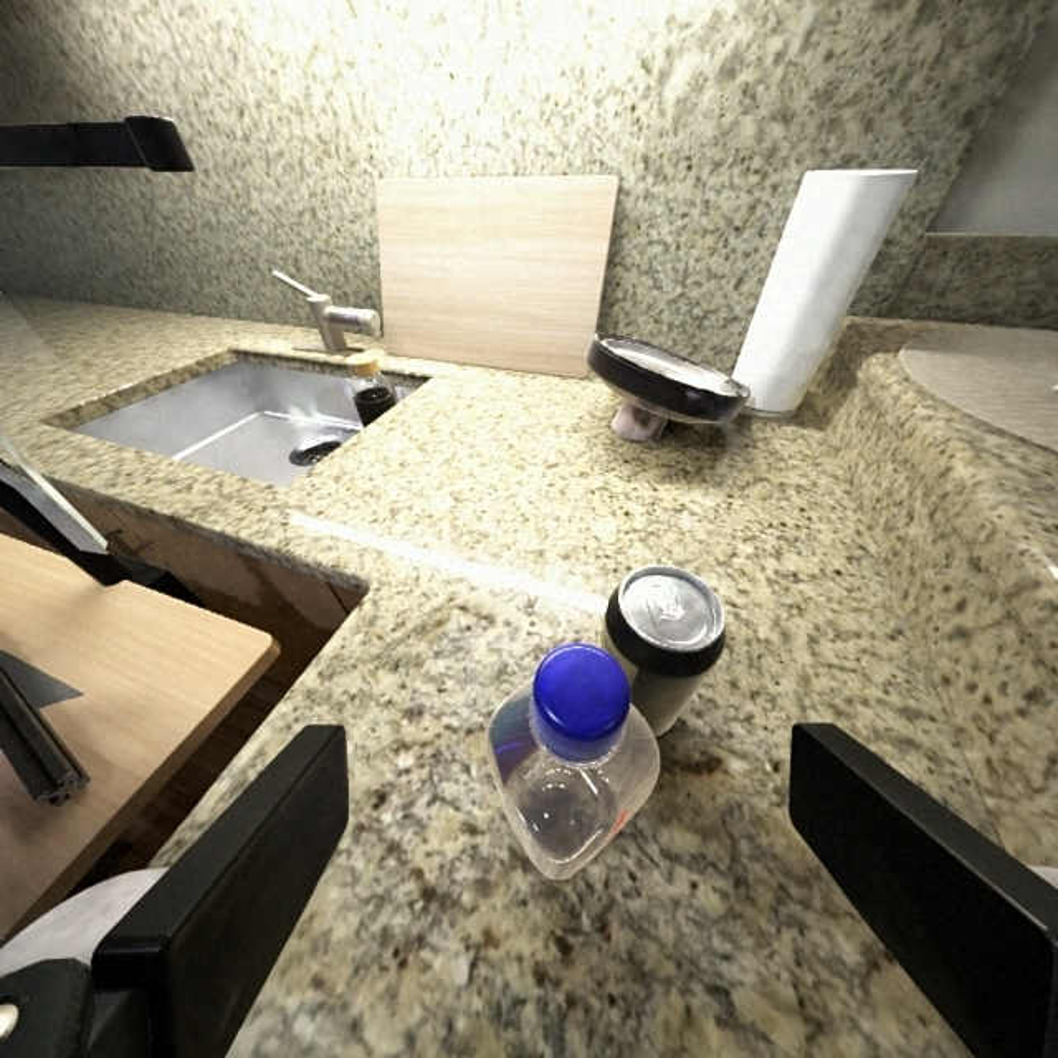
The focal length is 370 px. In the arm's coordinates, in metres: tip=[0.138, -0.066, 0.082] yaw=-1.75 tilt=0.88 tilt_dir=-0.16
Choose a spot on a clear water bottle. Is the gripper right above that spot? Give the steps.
Clear water bottle: at (539, 804)
Going straight down, the gripper lands at: (558, 786)
Offset right in the image ~ -0.007 m
Offset up in the image ~ -0.003 m
Image right, in the arm's axes = (cos(yaw), sin(yaw)) = (cos(-1.75), sin(-1.75)) = (-0.178, -0.984)
Image up, in the arm's axes = (-sin(yaw), cos(yaw)) = (0.984, -0.178)
Move = offset right * image right + offset up * image up = -0.007 * (-0.178, -0.984) + (-0.003) * (0.984, -0.178) = (-0.002, 0.007) m
Goal = tip + move = (0.138, -0.066) + (-0.002, 0.007) = (0.136, -0.059) m
Length of the move = sqrt((-0.002)**2 + 0.007**2) = 0.007 m
Lined up (within 0.02 m)? 0.007 < 0.02, so yes
